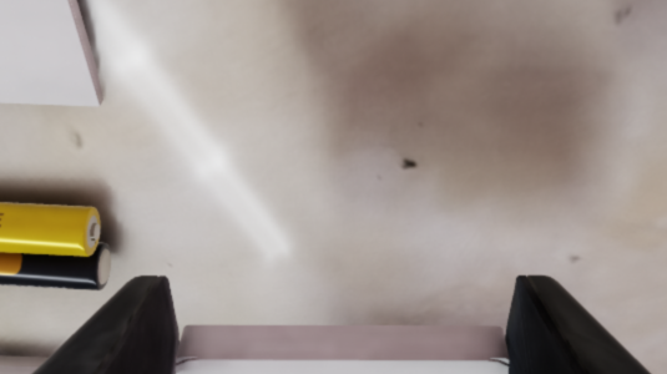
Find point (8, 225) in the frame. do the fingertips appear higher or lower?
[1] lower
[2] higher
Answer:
1
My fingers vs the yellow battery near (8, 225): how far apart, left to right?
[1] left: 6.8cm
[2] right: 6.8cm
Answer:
1
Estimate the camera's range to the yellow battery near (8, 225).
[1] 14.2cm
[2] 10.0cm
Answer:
1
